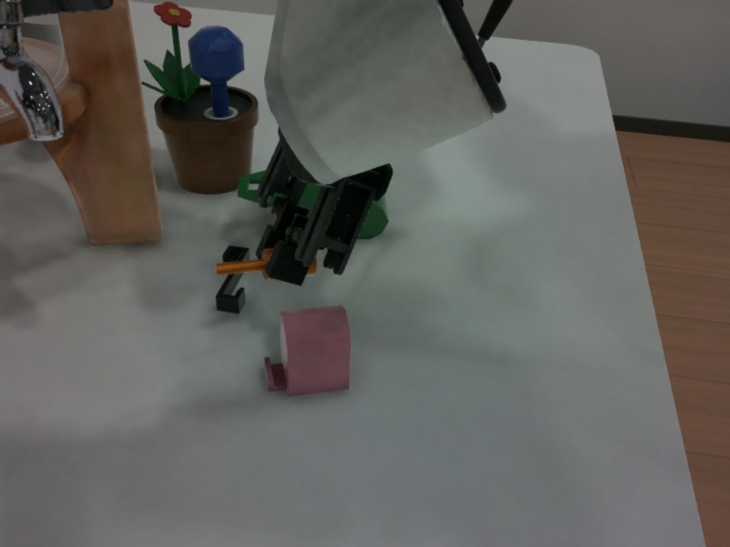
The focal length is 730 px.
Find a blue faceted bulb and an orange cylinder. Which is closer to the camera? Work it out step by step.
Blue faceted bulb: pixel (212, 44), depth ≈ 43.9 cm
Orange cylinder: pixel (261, 266), depth ≈ 36.0 cm
Depths: 36.0 < 43.9
Closer to the camera: orange cylinder
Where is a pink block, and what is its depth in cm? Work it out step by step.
Pixel: (308, 333)
Opposite edges: (302, 308), (312, 393)
Apparent span = √((312 − 302)² + (393 − 308)²) = 86 px
True span ≈ 4.1 cm
Depth = focal length × true span / apparent span = 730 × 4.1 / 86 = 34.8 cm
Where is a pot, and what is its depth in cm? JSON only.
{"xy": [210, 153], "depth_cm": 46.9}
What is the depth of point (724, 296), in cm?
168.0
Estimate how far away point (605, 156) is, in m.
0.56
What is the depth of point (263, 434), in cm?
32.2
